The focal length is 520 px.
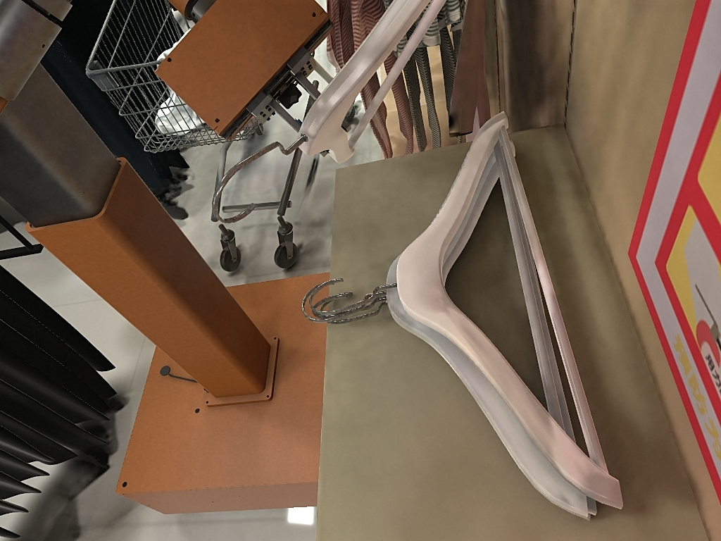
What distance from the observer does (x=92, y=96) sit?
1.736 metres

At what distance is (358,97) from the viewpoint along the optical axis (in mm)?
2352

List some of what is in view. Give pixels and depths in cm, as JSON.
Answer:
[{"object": "metal shopping cart", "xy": [101, 81], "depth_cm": 132.6}, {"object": "hanging garment", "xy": [477, 105], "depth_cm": 81.2}, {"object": "hanger", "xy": [322, 120], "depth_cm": 38.8}]

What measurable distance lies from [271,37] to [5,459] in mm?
1215

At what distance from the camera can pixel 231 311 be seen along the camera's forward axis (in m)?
1.133

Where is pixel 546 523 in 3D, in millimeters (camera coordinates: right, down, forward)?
(154, 209, 428)

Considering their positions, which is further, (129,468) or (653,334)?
(129,468)

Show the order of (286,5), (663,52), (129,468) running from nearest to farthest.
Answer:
1. (663,52)
2. (286,5)
3. (129,468)

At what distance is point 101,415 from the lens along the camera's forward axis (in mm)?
1518

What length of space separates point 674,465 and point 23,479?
1497mm

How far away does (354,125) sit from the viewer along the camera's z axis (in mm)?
2235

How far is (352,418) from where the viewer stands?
0.529 metres

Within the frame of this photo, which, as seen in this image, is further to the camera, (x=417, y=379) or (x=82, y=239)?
(x=82, y=239)

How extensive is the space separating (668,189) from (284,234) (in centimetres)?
144.1

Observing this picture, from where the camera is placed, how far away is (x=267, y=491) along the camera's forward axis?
116.3cm

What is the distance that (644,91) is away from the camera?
1.325ft

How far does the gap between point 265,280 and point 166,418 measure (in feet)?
2.139

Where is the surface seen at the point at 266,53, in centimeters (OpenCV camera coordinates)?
(-9.1, -21.0, 50.0)
